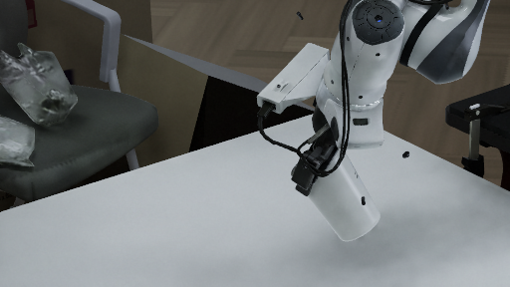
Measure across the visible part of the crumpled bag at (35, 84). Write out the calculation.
Physical span ≈ 17.5 cm
Endpoints: (20, 55), (57, 124)
Span in the image = √((57 − 20)² + (124 − 55)²) = 78 px
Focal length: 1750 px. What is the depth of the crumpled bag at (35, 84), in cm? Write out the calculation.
Distance = focal length × physical span / span in the image = 1750 × 17.5 / 78 = 392.6 cm
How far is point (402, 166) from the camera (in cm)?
291.4
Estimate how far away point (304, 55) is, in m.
2.454
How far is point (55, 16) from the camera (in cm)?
431.8
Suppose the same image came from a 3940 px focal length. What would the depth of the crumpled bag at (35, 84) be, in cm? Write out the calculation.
Distance = focal length × physical span / span in the image = 3940 × 17.5 / 78 = 884.0 cm
